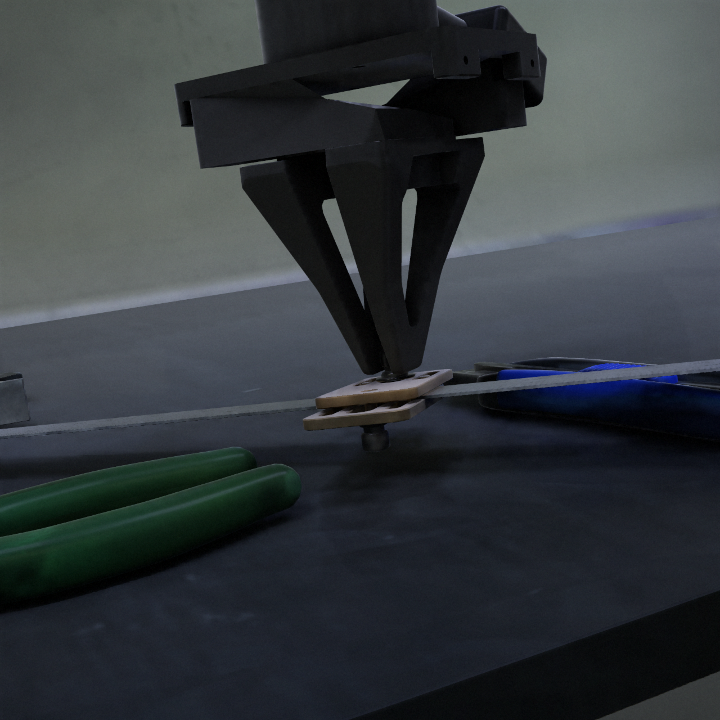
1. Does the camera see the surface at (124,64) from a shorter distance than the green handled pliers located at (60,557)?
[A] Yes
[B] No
B
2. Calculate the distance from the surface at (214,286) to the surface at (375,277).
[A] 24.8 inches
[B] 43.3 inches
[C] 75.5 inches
A
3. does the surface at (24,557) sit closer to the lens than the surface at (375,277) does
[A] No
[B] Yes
B
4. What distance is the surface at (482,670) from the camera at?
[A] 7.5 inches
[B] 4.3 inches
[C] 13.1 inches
A
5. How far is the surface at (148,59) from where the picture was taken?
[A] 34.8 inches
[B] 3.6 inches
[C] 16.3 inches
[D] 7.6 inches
A
